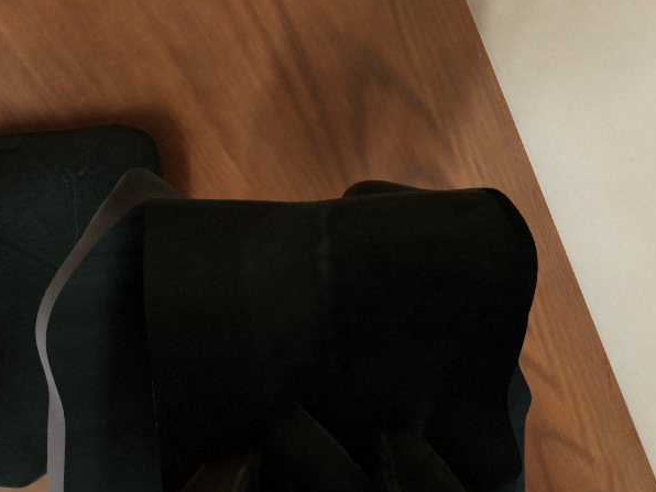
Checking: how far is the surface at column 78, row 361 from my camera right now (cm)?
~8.5 cm
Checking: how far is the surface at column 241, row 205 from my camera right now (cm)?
~8.8 cm
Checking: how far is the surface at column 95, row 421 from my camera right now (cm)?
~8.7 cm
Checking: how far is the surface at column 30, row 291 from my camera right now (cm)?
~23.6 cm
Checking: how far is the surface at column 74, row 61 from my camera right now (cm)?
~26.0 cm
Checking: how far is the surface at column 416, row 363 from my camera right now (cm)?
~8.5 cm
